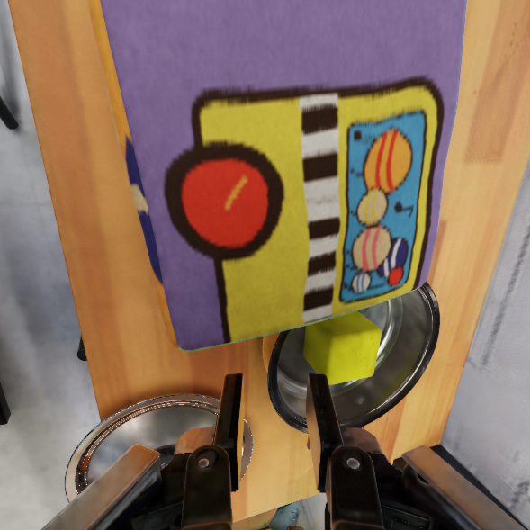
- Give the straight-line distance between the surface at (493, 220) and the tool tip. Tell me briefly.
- Measured from the fingertips, the surface at (493, 220) is 17.5cm away.
